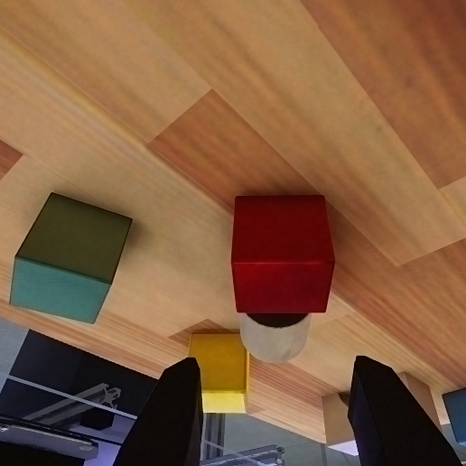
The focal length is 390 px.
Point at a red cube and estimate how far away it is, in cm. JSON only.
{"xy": [297, 268], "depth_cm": 11.4}
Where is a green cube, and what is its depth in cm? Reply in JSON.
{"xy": [83, 260], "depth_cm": 12.2}
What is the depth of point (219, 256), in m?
0.157
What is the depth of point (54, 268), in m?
0.117
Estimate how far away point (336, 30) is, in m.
0.094
